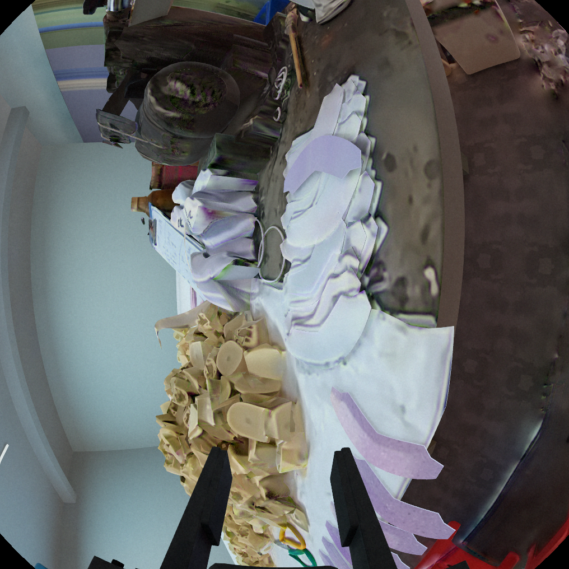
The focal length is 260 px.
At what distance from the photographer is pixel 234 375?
29.6 cm

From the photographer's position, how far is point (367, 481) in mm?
162

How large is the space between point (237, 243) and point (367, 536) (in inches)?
12.68

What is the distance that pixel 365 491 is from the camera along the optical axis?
0.239 ft

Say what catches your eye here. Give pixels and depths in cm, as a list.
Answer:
- machine [174, 56]: 23.6 cm
- wooden stick [290, 22]: 21.7 cm

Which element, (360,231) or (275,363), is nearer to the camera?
(360,231)

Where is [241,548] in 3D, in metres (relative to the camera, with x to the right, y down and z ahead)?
(-0.113, 0.685, 0.421)

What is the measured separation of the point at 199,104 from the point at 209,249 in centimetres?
20.1

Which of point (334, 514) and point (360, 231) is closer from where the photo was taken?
point (360, 231)

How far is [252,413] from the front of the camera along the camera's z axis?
0.261 meters

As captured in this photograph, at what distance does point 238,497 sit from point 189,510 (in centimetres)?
30.0

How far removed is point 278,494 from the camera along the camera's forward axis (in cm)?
26.7

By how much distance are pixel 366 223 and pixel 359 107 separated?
9.4cm

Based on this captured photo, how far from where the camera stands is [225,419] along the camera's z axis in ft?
1.007

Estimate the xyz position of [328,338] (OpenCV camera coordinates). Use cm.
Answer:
(3.5, 4.3, 20.2)

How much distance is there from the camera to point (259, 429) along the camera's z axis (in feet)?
0.836

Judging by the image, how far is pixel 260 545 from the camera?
1.127 feet

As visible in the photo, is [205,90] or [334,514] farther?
[205,90]
